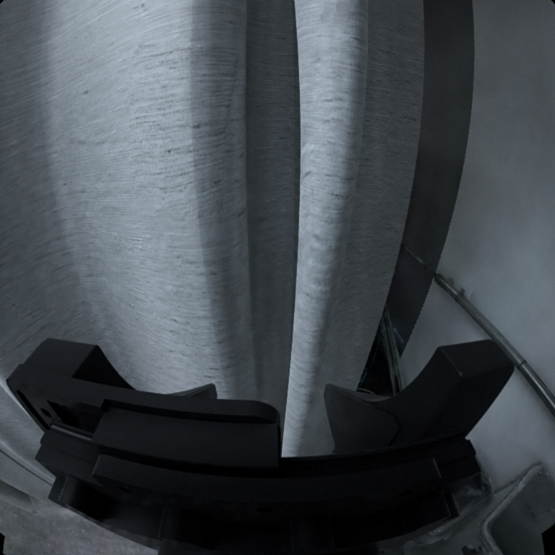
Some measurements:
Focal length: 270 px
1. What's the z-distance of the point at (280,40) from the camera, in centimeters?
The point at (280,40) sits about 17.5 cm away.
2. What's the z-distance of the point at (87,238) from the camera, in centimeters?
The point at (87,238) sits about 20.6 cm away.
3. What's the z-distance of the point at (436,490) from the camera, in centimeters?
The point at (436,490) sits about 2.8 cm away.
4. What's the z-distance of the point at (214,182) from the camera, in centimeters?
The point at (214,182) sits about 16.0 cm away.
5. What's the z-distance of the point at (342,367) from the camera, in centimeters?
The point at (342,367) sits about 47.2 cm away.
